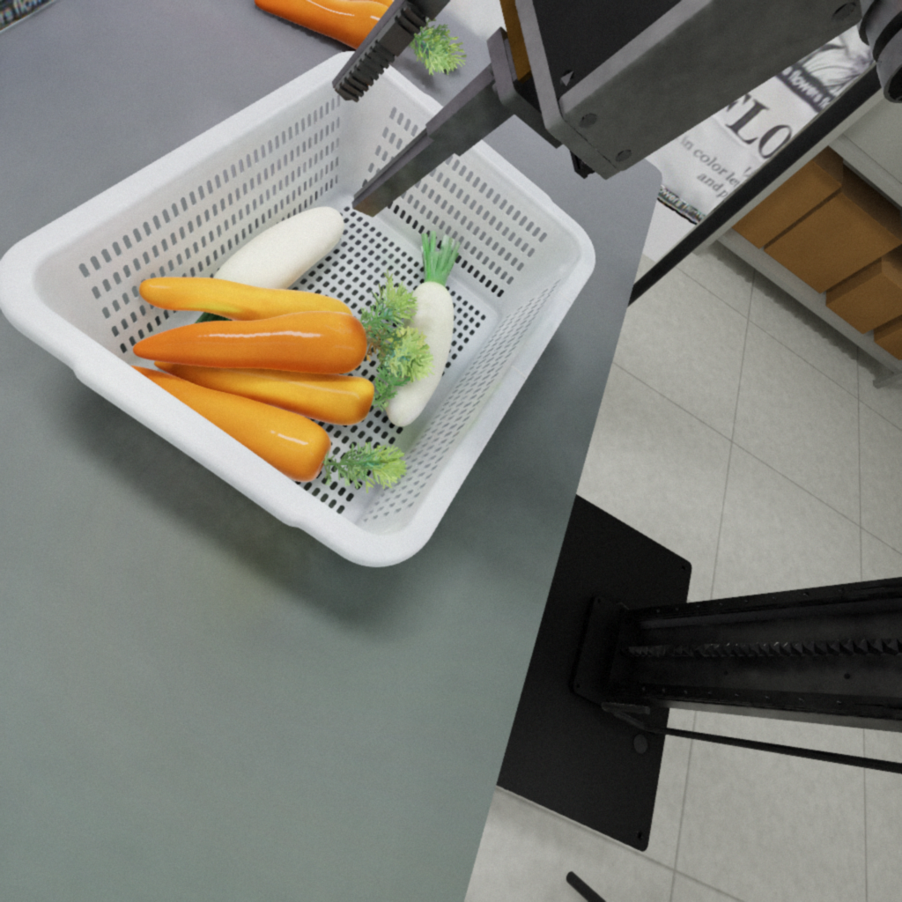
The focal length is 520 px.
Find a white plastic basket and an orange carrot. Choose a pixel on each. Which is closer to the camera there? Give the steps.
White plastic basket: pixel (462, 397), depth: about 39.9 cm
Orange carrot: pixel (336, 350), depth: about 35.4 cm
Compare the depths: 35.4 < 39.9
Closer: orange carrot
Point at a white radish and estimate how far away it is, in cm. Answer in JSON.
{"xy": [275, 250], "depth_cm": 38.8}
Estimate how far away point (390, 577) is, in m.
0.38
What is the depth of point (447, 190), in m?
0.45
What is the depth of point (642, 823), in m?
0.82
